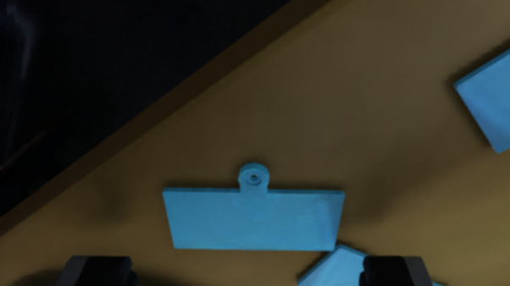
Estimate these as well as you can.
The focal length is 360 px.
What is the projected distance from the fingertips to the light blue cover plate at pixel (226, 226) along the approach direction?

Around 0.5 inches.

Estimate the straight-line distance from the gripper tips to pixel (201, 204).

Around 0.9 inches.

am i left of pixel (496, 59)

Yep.

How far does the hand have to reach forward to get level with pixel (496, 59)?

Around 0.5 inches.

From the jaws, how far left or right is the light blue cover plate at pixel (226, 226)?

Left by 0.3 inches.

